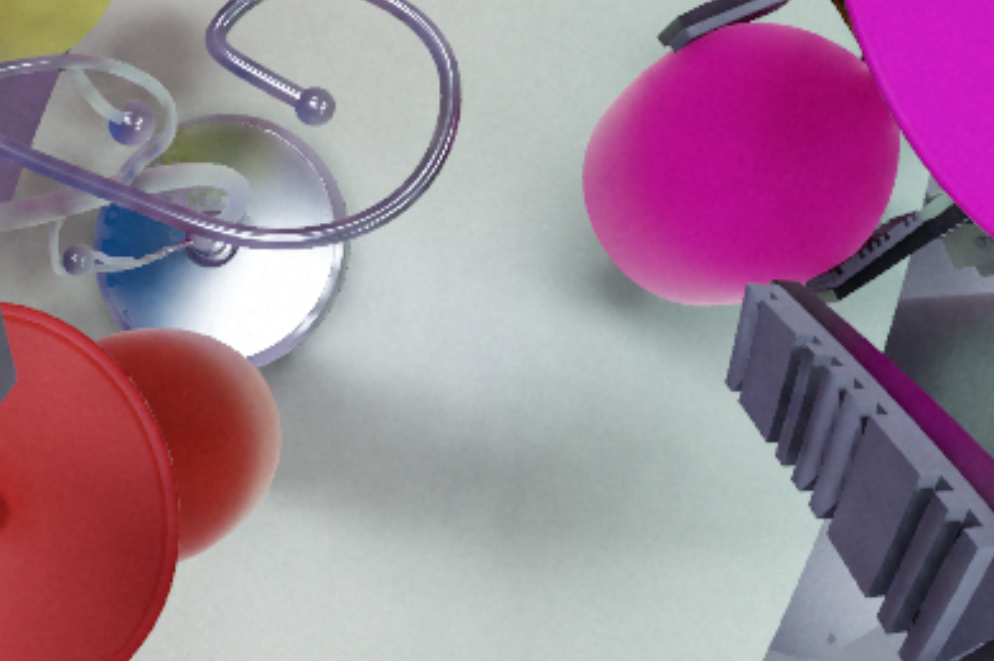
The distance separating the silver metal wine glass rack at x=184, y=255 from the fingertips is 363 millimeters.
The forward offset of the spot at pixel x=303, y=166 from the gripper's fingertips along the gripper's axis is 346 millimeters.
With respect to the gripper tips, the lateral displacement of the spot at pixel x=222, y=616 is 98 millimeters left.
The side of the gripper that the spot at pixel x=303, y=166 is on is the left.
Horizontally, the spot at pixel x=125, y=527 is offset from the gripper to the left.
